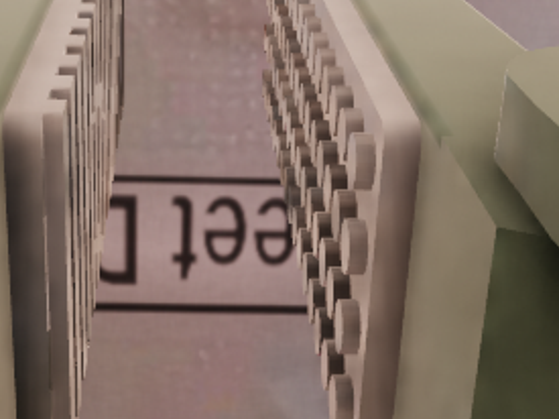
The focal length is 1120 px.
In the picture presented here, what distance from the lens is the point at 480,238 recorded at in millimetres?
47

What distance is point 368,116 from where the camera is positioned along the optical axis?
0.06 m

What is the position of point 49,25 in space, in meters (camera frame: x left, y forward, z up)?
(0.015, 0.072, 0.012)

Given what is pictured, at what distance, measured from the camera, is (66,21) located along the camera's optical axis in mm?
73

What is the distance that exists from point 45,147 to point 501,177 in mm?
23

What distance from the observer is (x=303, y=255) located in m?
0.08

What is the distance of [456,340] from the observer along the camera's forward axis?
0.165 feet

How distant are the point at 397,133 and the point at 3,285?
22 mm

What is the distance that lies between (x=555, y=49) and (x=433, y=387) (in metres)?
0.02

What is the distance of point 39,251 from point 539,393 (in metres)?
0.03

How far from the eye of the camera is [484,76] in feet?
0.20

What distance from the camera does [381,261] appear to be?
2.37 inches

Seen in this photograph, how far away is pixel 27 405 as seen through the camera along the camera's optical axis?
0.205ft

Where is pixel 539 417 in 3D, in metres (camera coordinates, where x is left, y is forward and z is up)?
(-0.011, 0.047, -0.009)

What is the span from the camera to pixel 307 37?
0.267 feet

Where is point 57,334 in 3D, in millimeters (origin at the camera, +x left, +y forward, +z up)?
(12, 62, -7)

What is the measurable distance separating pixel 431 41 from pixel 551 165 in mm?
28
